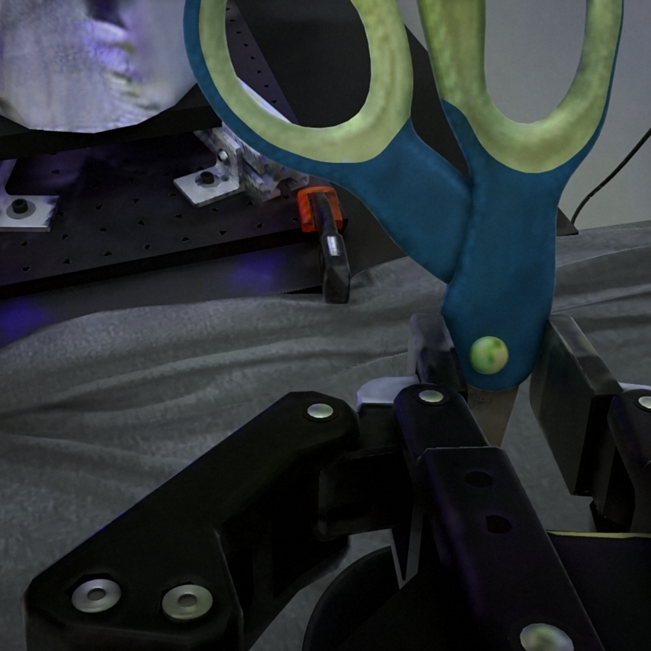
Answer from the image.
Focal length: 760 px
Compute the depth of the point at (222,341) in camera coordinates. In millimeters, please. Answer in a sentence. The estimated depth of the point at (222,341) from the camera is 442 mm.
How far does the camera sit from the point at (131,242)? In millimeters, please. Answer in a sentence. The depth at the point at (131,242) is 506 mm.
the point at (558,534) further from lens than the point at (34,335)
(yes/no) No
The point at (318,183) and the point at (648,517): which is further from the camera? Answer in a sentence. Measured from the camera, the farther of the point at (318,183) and the point at (648,517) is the point at (318,183).
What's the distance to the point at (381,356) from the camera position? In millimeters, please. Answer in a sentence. The distance from the camera to the point at (381,356) is 457 mm.
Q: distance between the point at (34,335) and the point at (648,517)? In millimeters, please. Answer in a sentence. Between the point at (34,335) and the point at (648,517), the distance is 405 mm.
